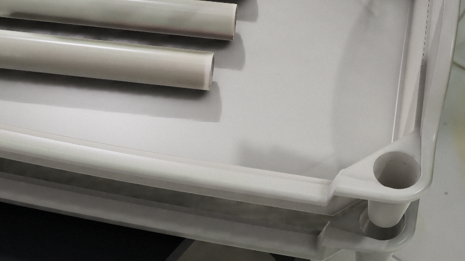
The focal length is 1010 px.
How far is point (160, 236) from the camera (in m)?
0.691
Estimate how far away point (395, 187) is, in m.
0.626
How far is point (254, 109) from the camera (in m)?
0.696
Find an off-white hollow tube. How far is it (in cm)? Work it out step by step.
Location: (132, 60)
Opposite edges: (77, 76), (81, 38)
Span in pixels = √((81 − 77)² + (76 − 38)²) = 38 px
Actual span ≈ 2.6 cm
Distance from the camera = focal length × actual span ÷ span in pixels = 1010 × 2.6 ÷ 38 = 69.1 cm
